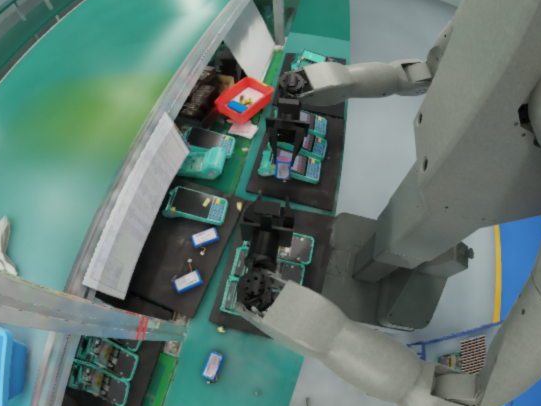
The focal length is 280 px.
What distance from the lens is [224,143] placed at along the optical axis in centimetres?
84.8

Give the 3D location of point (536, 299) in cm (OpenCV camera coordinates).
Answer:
(32.4, 10.2, 22.2)

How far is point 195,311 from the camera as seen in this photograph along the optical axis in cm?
63.7

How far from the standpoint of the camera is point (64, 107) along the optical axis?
438 mm

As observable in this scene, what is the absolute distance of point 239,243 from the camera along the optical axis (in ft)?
2.394

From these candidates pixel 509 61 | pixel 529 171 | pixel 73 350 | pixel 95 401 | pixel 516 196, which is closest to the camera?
pixel 509 61

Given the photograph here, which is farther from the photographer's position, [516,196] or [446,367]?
[516,196]

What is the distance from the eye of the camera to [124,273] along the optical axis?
393mm

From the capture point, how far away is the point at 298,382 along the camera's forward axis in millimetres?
1212

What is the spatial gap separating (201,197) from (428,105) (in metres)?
0.587

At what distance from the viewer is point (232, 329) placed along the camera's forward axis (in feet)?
2.080

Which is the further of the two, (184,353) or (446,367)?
(184,353)

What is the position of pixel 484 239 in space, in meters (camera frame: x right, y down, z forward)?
(1.455, 0.208, 1.542)

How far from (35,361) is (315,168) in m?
0.770

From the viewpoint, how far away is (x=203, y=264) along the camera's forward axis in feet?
2.270

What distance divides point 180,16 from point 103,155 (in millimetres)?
439

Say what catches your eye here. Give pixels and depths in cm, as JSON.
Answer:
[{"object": "grey metal post", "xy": [55, 310], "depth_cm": 21.3}, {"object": "paper sheet", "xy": [135, 173], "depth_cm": 38.5}]

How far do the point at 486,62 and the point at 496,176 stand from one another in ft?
0.684
